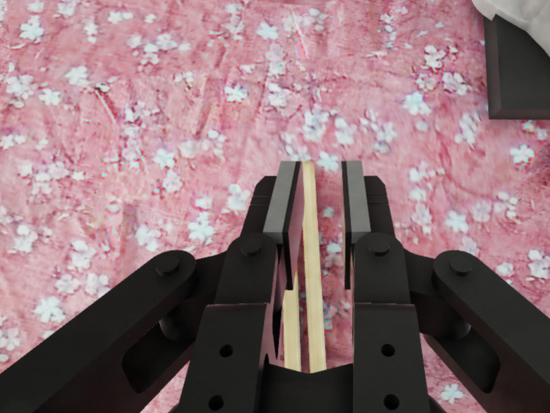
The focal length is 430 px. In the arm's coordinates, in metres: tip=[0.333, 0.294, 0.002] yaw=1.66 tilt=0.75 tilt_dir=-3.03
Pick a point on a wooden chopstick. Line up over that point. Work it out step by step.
Wooden chopstick: at (312, 217)
Going straight down, the gripper lands at: (328, 209)
Gap right in the picture ≈ -0.007 m
Gap up in the picture ≈ -0.004 m
Picture right, in the arm's axes = (cos(yaw), sin(yaw)) = (cos(1.66), sin(1.66)) = (-0.089, 0.996)
Picture up, in the arm's axes = (-sin(yaw), cos(yaw)) = (-0.996, -0.089)
Move = gap right × picture right + gap up × picture up = -0.007 × (-0.089, 0.996) + (-0.004) × (-0.996, -0.089) = (0.005, -0.007) m
New position = tip + move = (0.333, 0.294) + (0.005, -0.007) = (0.338, 0.287) m
Length of the move = √(0.005² + (-0.007)²) = 0.009 m
Lined up to begin with (within 0.02 m)? 0.009 < 0.02, so yes
